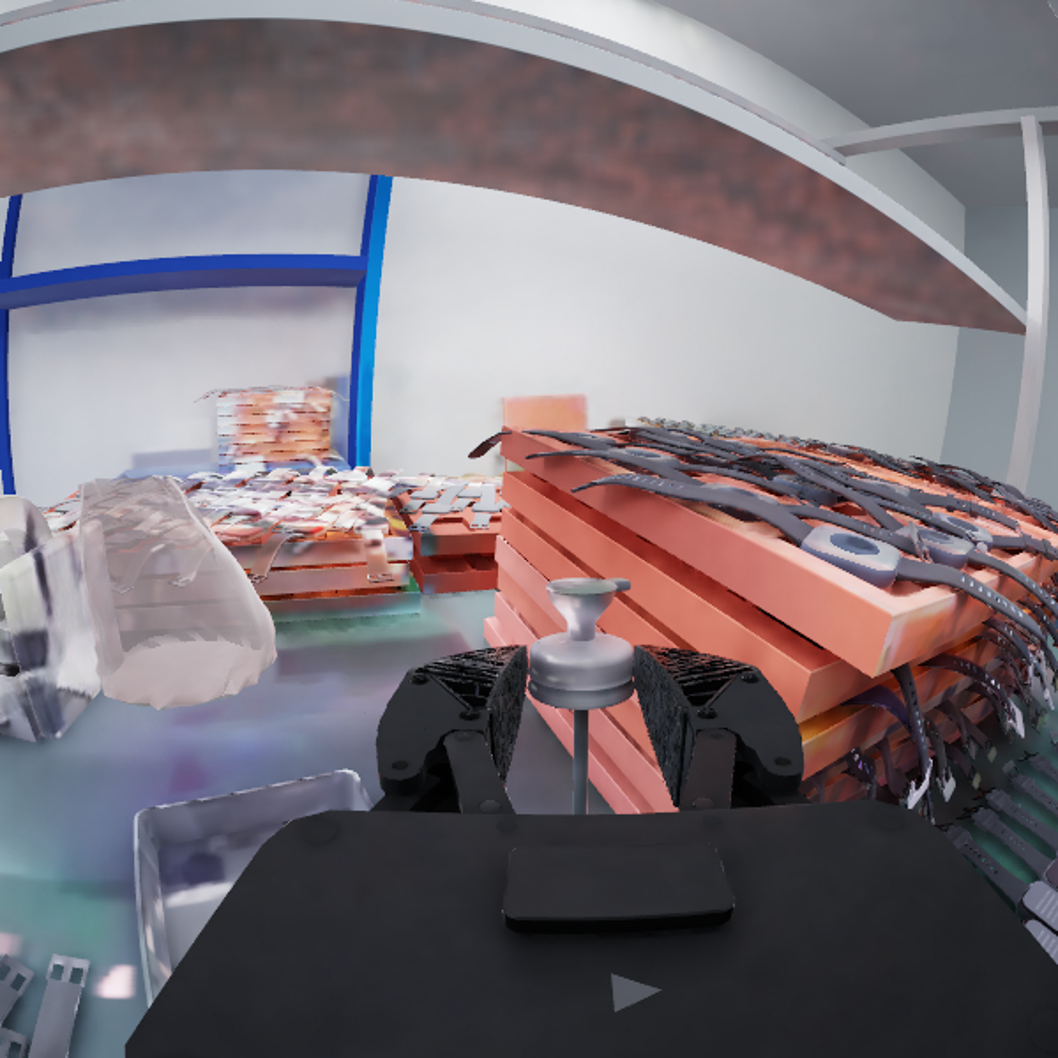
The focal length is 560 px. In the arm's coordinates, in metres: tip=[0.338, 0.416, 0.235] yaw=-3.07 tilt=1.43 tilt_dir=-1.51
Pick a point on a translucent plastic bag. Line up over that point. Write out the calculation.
Translucent plastic bag: at (221, 640)
Going straight down, the gripper lands at: (543, 933)
Gap right in the image ≈ -0.263 m
Gap up in the image ≈ 0.170 m
Image right, in the arm's axes = (cos(yaw), sin(yaw)) = (cos(-3.07), sin(-3.07)) = (-0.997, -0.072)
Image up, in the arm's axes = (-sin(yaw), cos(yaw)) = (0.072, -0.997)
Move = gap right × image right + gap up × image up = -0.263 × (-0.997, -0.072) + 0.170 × (0.072, -0.997) = (0.274, -0.151) m
New position = tip + move = (0.338, 0.416) + (0.274, -0.151) = (0.612, 0.265) m
Length of the move = √(0.274² + (-0.151)²) = 0.313 m
Already lined up (within 0.02 m)? 0.313 ≥ 0.02, so no
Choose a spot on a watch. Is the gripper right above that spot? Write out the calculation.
Watch: at (1020, 892)
Going straight down, the gripper lands at: (543, 933)
Gap right in the image ≈ 0.309 m
Gap up in the image ≈ -0.015 m, after correcting for the viewing angle (in raw pixels, the point is above the landing spot)
Image right, in the arm's axes = (cos(yaw), sin(yaw)) = (cos(-3.07), sin(-3.07)) = (-0.997, -0.072)
Image up, in the arm's axes = (-sin(yaw), cos(yaw)) = (0.072, -0.997)
Move = gap right × image right + gap up × image up = 0.309 × (-0.997, -0.072) + (-0.015) × (0.072, -0.997) = (-0.309, -0.007) m
New position = tip + move = (0.338, 0.416) + (-0.309, -0.007) = (0.029, 0.409) m
Length of the move = √((-0.309)² + (-0.007)²) = 0.309 m
Lined up (within 0.02 m)? 0.309 ≥ 0.02, so no
